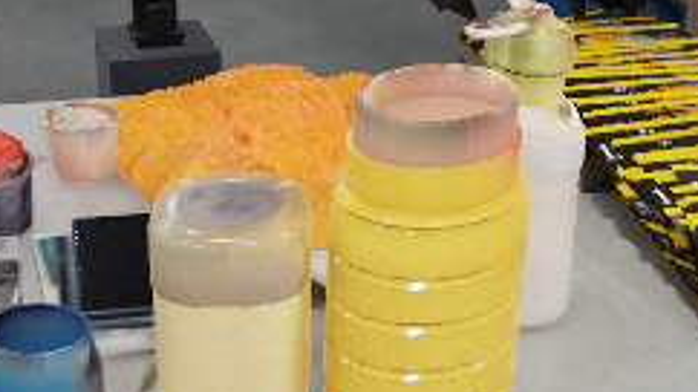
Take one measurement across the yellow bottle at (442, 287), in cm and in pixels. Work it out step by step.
Actual size ≈ 13.2 cm
Edges: (326, 283), (521, 290)
Size in pixels = √((521 − 326)² + (290 − 283)²) = 195 px
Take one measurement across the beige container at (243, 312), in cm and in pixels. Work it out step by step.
Actual size ≈ 10.7 cm
Edges: (152, 305), (311, 305)
Size in pixels = 311 − 152 = 159 px
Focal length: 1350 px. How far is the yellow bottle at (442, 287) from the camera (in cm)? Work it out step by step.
Distance = focal length × actual size ÷ size in pixels = 1350 × 13.2 ÷ 195 = 91.4 cm
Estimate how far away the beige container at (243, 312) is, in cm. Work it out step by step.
Distance = focal length × actual size ÷ size in pixels = 1350 × 10.7 ÷ 159 = 90.8 cm
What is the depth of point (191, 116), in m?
1.360
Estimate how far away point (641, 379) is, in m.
1.014
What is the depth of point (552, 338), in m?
1.066
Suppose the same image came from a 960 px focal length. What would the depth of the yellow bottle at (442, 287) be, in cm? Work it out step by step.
Distance = focal length × actual size ÷ size in pixels = 960 × 13.2 ÷ 195 = 65.0 cm
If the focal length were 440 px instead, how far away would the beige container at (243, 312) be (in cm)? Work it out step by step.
Distance = focal length × actual size ÷ size in pixels = 440 × 10.7 ÷ 159 = 29.6 cm
